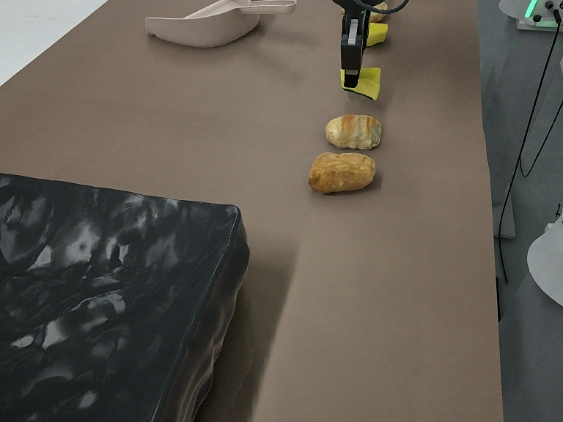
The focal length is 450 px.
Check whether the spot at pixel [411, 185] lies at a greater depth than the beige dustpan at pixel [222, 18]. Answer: No.
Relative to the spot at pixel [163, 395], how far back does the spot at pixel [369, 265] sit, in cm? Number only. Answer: 19.7
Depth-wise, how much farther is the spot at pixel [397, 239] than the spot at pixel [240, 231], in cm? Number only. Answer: 11.0
